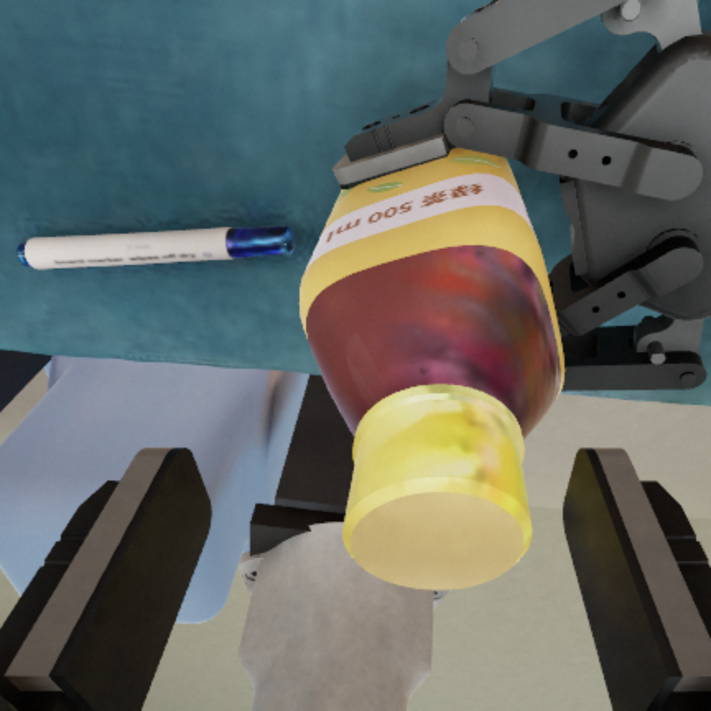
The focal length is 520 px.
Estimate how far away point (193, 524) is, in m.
0.09
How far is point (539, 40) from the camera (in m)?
0.13
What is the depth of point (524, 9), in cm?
12.4
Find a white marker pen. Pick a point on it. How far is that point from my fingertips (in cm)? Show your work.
Where the fingertips would meet: at (385, 480), depth ≈ 9.4 cm
White marker pen: at (60, 250), depth ≈ 27.4 cm
Ahead = object depth - fingertip depth = 27.4 - 9.4 = 18.0 cm
Right of the fingertips ≈ -18.5 cm
Down from the fingertips ≈ -7.8 cm
Straight-line distance = √(ahead² + right² + down²) = √(18.0² + (-18.5)² + (-7.8)²) = 27.0 cm
